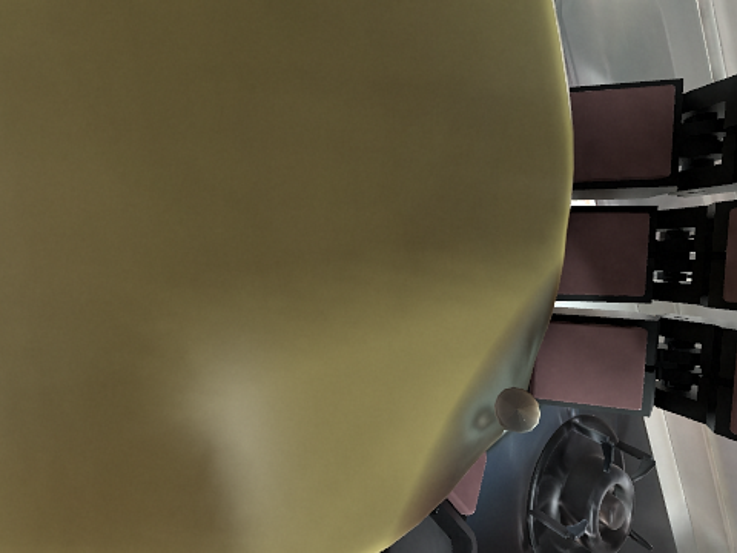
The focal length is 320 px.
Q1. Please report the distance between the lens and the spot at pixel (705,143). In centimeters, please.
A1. approximately 8.5 cm

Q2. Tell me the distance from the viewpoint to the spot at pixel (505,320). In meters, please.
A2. approximately 0.081 m

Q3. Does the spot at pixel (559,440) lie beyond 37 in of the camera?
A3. no

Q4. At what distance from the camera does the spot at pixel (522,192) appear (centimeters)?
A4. approximately 6.9 cm

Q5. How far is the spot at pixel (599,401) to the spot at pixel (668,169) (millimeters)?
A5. approximately 66 mm

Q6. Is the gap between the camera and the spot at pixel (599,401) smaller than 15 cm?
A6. yes

